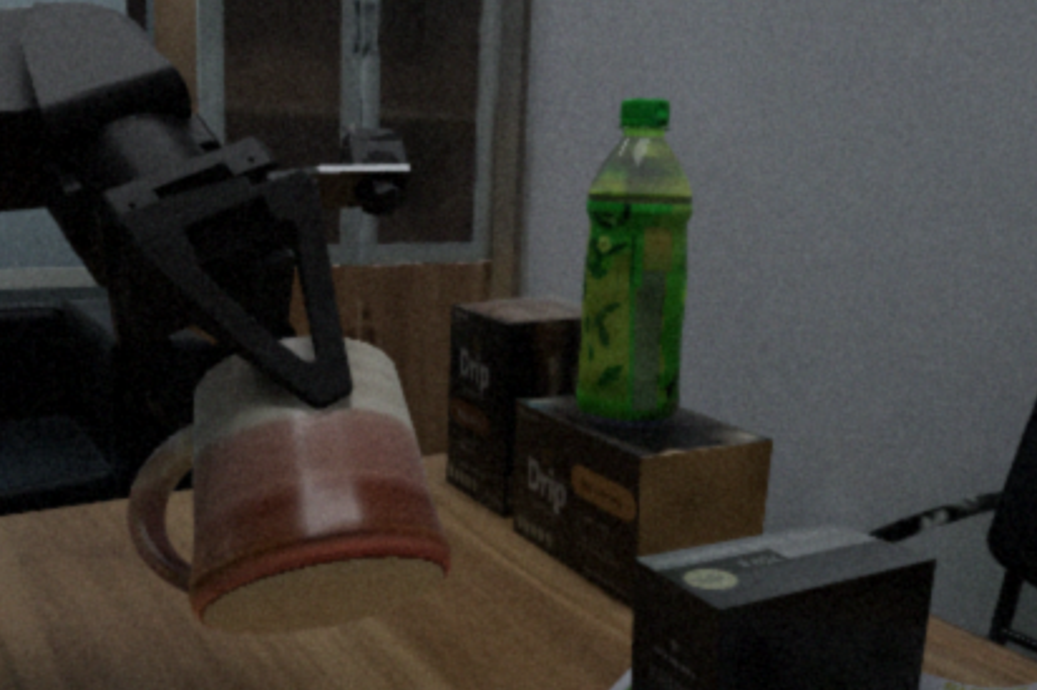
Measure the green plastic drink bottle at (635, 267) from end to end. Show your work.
Actual size ~ 18.5 cm
Edges: (626, 427), (643, 126)
Apparent size = sqrt((643 - 626)**2 + (427 - 126)**2) = 301 px
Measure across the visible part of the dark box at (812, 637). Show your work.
Actual size ~ 14.8 cm
Edges: (631, 670), (928, 616)
Apparent size = sqrt((928 - 631)**2 + (670 - 616)**2) = 302 px
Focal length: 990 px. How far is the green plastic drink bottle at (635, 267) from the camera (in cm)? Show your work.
Depth = focal length * actual size / apparent size = 990 * 18.5 / 301 = 60.8 cm
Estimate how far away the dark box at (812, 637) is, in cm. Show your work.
Depth = focal length * actual size / apparent size = 990 * 14.8 / 302 = 48.5 cm
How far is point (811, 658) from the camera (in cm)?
45.2
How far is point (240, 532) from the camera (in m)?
0.31
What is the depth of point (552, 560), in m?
0.66
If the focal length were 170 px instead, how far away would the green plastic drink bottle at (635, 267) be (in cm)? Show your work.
Depth = focal length * actual size / apparent size = 170 * 18.5 / 301 = 10.4 cm
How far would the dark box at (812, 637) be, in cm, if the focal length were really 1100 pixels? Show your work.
Depth = focal length * actual size / apparent size = 1100 * 14.8 / 302 = 53.9 cm
